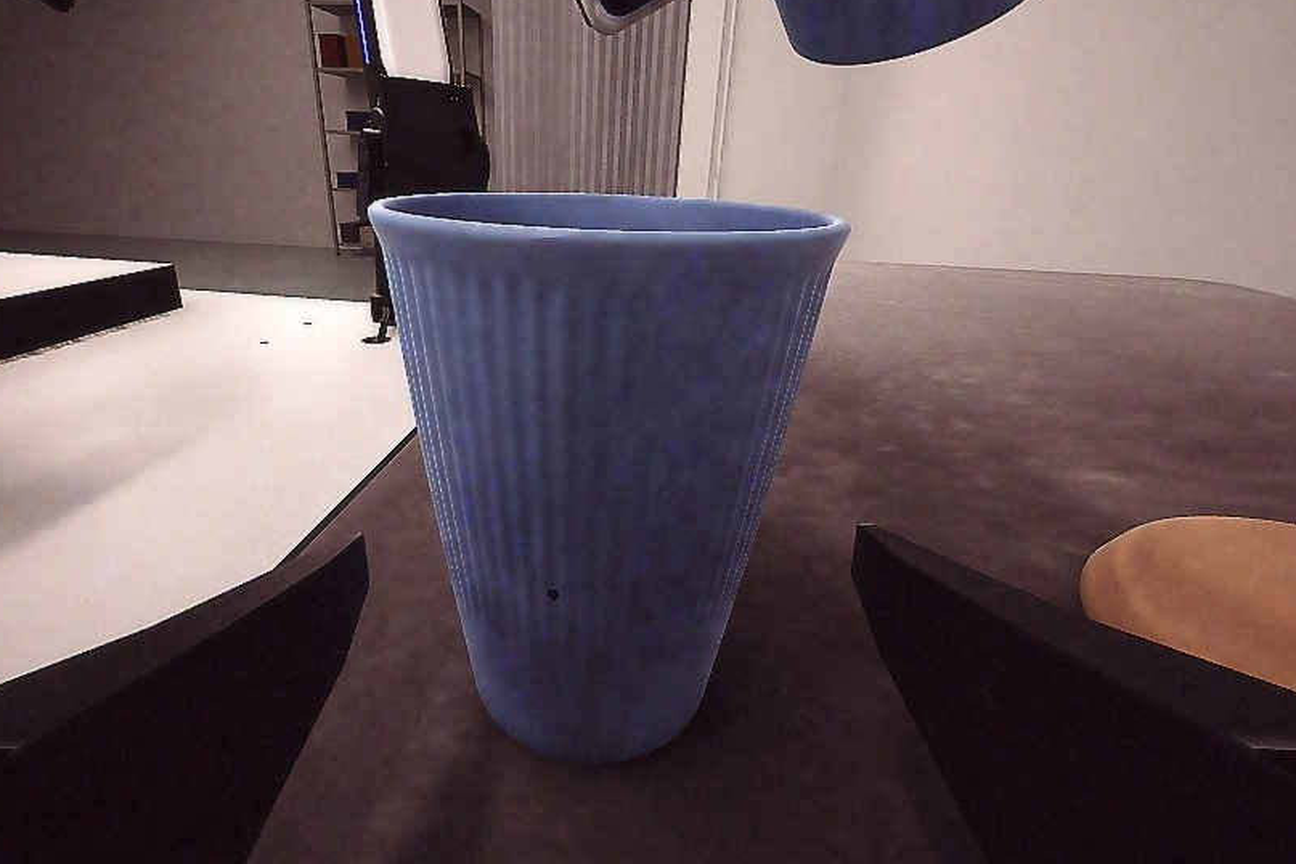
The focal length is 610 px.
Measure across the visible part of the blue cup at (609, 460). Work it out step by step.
Real size ≈ 12.5 cm
Edges: (609, 194), (609, 762)
Size in pixels = 762 - 194 = 568 px
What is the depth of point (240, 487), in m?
0.226
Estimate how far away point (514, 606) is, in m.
0.107
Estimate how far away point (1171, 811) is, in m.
0.053
